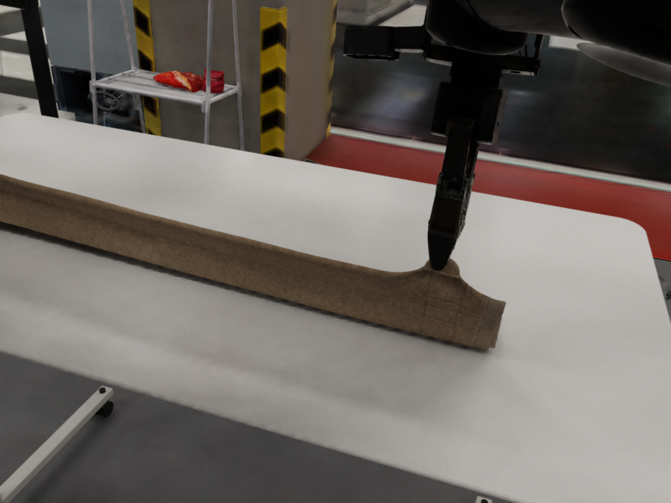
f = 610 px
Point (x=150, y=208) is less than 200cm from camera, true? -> yep
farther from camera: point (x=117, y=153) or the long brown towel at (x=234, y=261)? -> point (x=117, y=153)
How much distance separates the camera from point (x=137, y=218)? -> 68.6cm
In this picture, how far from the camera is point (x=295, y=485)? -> 143.0cm
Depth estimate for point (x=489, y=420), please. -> 57.1cm
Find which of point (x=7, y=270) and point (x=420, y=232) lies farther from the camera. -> point (x=420, y=232)
